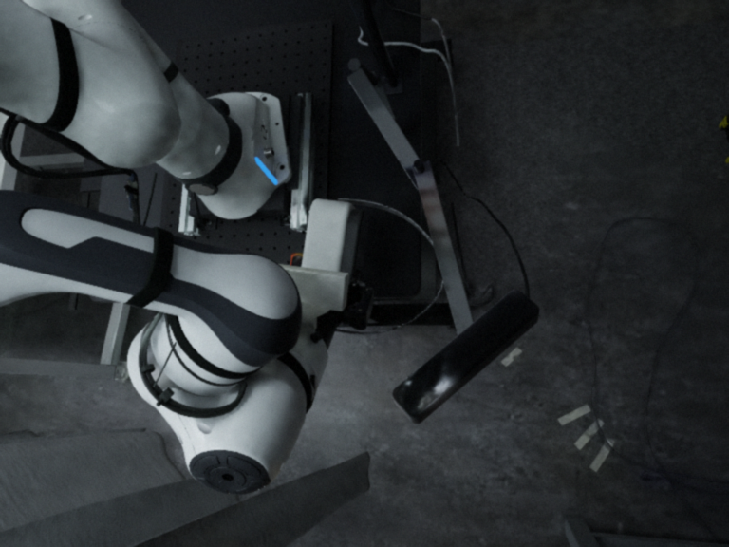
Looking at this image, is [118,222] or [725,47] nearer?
[118,222]

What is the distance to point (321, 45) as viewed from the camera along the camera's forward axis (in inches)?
38.74

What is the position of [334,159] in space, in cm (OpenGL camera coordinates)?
(-5.1, 19.5, -94.5)

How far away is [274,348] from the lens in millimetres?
447

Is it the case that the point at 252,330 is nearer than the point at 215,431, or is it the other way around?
the point at 252,330

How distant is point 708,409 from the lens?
162.5cm

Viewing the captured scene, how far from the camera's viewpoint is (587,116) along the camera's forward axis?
6.210 feet

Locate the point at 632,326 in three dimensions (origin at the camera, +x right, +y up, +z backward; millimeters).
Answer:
(833, -164, -1722)

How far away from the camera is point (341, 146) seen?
0.95 meters

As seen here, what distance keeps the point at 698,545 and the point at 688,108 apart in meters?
1.31

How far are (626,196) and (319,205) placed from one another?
1.40 metres

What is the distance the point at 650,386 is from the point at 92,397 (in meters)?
1.98

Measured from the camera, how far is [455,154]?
1.98 metres

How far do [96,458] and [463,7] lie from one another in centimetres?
199.4

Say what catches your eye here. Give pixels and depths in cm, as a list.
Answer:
- headset (340, 230): 74.5 cm

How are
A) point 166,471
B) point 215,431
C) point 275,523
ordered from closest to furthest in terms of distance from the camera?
point 215,431, point 275,523, point 166,471

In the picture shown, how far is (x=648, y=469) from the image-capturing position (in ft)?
5.34

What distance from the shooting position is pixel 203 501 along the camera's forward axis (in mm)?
1663
